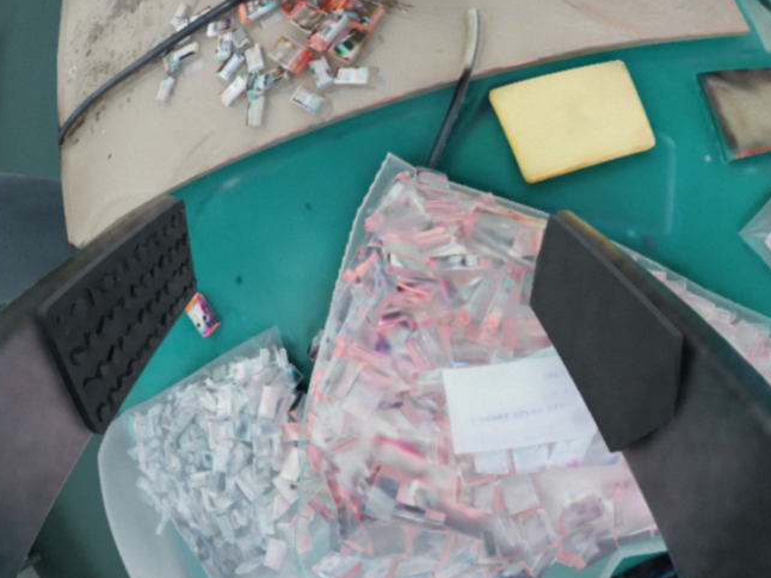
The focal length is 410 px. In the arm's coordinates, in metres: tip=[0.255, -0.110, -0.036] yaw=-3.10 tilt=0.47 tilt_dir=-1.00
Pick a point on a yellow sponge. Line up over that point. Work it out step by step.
Yellow sponge: pixel (541, 108)
Where the gripper would land: (398, 250)
Gap right in the image ~ 0.052 m
Gap up in the image ~ 0.060 m
Image right, in the arm's axes = (cos(yaw), sin(yaw)) = (cos(-3.10), sin(-3.10)) = (-0.999, -0.042)
Image up, in the arm's axes = (-sin(yaw), cos(yaw)) = (0.042, -0.999)
Move = gap right * image right + gap up * image up = 0.052 * (-0.999, -0.042) + 0.060 * (0.042, -0.999) = (-0.049, -0.062) m
Goal = tip + move = (0.255, -0.110) + (-0.049, -0.062) = (0.206, -0.172) m
Distance to move = sqrt((-0.049)**2 + (-0.062)**2) = 0.079 m
Lined up already (within 0.02 m)? 0.079 >= 0.02, so no
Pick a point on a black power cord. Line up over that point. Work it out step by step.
Black power cord: pixel (217, 11)
Where the gripper would land: (398, 250)
Gap right in the image ~ -0.097 m
Gap up in the image ~ 0.120 m
Image right, in the arm's axes = (cos(yaw), sin(yaw)) = (cos(-3.10), sin(-3.10)) = (-0.999, -0.042)
Image up, in the arm's axes = (-sin(yaw), cos(yaw)) = (0.042, -0.999)
Move = gap right * image right + gap up * image up = -0.097 * (-0.999, -0.042) + 0.120 * (0.042, -0.999) = (0.102, -0.116) m
Goal = tip + move = (0.255, -0.110) + (0.102, -0.116) = (0.357, -0.226) m
Distance to move = sqrt(0.102**2 + (-0.116)**2) = 0.154 m
Lined up already (within 0.02 m)? 0.154 >= 0.02, so no
